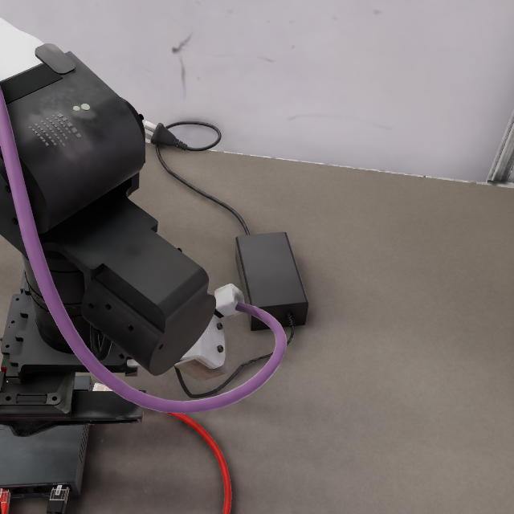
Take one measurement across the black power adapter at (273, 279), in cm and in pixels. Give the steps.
Actual span: about 6.6 cm
Edges: (240, 287), (299, 274)
Span in pixels = sqrt((299 - 240)^2 + (287 - 274)^2) = 60 px
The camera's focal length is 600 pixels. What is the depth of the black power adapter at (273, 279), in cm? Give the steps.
Depth = focal length * actual span / span in pixels = 600 * 6.6 / 60 = 66.0 cm
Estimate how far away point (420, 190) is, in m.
0.801
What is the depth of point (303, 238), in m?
0.725
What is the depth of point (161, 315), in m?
0.309
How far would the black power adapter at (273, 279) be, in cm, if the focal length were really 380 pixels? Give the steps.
Depth = focal length * actual span / span in pixels = 380 * 6.6 / 60 = 41.8 cm
